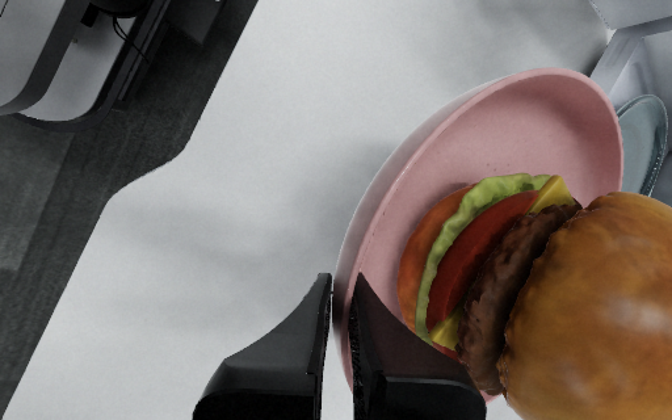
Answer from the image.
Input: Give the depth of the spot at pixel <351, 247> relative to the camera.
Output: 9.8 cm
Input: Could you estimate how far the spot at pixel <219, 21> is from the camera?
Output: 74.9 cm
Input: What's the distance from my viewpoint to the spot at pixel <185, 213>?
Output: 18.1 cm
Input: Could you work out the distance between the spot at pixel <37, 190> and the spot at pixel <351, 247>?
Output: 99.9 cm
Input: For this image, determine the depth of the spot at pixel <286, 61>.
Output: 18.3 cm
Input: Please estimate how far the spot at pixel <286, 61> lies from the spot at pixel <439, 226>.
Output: 15.5 cm
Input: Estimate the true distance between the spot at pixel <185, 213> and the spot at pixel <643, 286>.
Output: 22.6 cm
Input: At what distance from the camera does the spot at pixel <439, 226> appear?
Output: 12.5 cm
